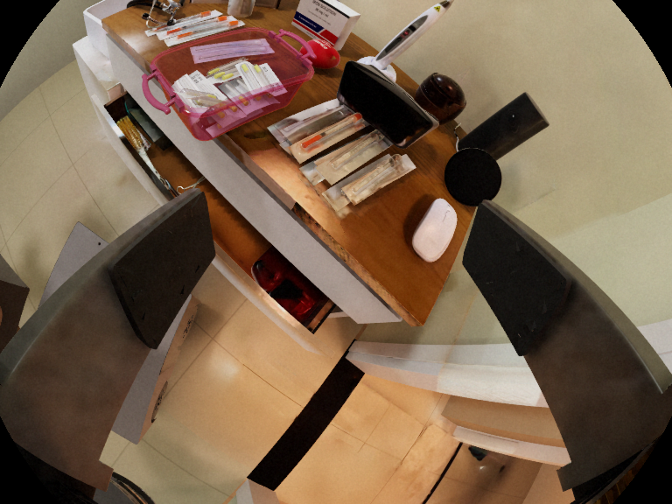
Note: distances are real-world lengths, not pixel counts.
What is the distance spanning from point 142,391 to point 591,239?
1.360 meters

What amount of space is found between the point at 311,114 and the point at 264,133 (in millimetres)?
74

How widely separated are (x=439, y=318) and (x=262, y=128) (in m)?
0.806

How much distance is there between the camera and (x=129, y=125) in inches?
19.06

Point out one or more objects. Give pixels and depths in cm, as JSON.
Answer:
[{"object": "black cylinder speaker", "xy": [503, 135], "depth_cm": 37.1}, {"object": "pink container", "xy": [190, 56], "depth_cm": 23.2}, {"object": "white computer mouse", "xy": [438, 224], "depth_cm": 33.5}, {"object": "syringe packet", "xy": [374, 142], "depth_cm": 32.9}, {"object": "stethoscope", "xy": [171, 24], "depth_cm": 26.7}, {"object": "black slab", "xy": [390, 105], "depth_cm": 30.9}]

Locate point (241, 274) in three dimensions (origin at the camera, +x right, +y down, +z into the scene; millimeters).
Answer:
(-168, 40, 439)

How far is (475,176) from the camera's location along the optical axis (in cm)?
37.6

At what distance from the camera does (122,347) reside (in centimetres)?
3.8

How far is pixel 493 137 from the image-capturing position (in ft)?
1.279

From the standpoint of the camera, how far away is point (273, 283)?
21.47 inches

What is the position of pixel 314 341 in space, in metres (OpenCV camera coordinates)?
(-0.040, 0.166, 0.458)

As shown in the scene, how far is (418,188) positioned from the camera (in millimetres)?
381

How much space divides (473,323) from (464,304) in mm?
113

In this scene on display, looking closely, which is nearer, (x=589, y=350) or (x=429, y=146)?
(x=589, y=350)

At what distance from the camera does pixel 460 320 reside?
0.730 meters

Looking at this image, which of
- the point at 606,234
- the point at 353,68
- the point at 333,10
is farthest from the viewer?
the point at 606,234

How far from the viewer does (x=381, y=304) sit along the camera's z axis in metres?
0.356
